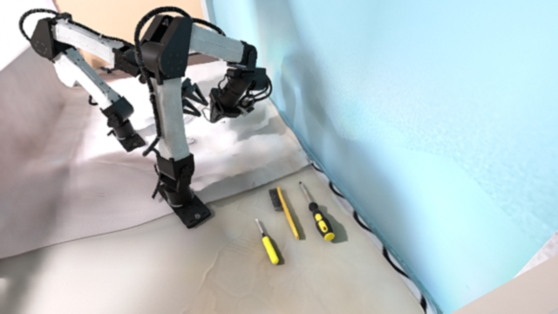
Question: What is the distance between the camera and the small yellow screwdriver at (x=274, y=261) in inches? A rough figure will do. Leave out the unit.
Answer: 23

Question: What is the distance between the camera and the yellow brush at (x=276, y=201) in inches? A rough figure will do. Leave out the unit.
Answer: 28

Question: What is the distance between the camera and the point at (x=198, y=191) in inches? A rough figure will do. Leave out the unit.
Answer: 31

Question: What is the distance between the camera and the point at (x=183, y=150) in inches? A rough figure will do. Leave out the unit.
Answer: 26

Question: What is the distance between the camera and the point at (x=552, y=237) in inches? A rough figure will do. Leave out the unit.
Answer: 9

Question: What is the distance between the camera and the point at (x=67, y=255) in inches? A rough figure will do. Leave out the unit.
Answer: 25

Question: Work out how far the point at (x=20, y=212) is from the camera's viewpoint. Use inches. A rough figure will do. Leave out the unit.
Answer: 29

